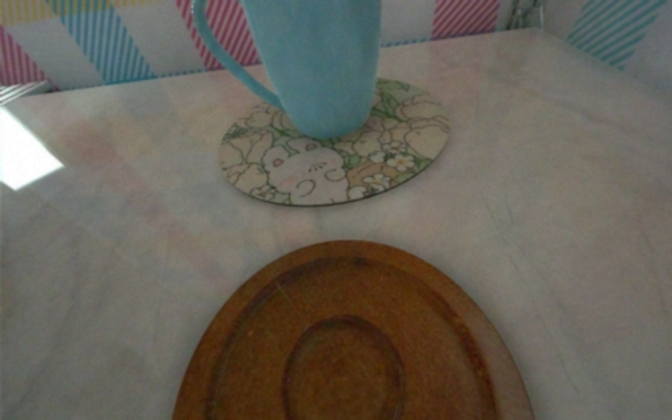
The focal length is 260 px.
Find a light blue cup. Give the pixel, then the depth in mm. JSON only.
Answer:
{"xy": [343, 40], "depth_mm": 138}

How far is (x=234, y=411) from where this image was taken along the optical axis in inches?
3.24

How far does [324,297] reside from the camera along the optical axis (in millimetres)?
104

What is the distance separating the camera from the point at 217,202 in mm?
166

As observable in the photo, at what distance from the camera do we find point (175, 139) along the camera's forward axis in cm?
23.0

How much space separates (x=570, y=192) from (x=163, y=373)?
0.21 m

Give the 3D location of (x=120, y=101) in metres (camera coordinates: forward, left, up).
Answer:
(0.314, 0.263, 0.132)

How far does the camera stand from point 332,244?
0.386 ft

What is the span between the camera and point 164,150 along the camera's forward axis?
0.22m

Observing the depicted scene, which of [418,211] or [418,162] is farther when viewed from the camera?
[418,162]

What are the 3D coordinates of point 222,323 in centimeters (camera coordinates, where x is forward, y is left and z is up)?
(10.0, 4.4, -4.4)

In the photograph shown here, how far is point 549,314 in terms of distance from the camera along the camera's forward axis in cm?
9.8

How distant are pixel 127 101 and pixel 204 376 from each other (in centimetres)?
35.6

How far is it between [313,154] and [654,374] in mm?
181

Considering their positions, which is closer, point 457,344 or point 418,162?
point 457,344

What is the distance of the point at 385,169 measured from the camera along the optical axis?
0.532 ft

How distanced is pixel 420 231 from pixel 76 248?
0.20 m

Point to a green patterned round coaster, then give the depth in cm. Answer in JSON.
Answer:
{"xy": [373, 152], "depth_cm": 17.6}
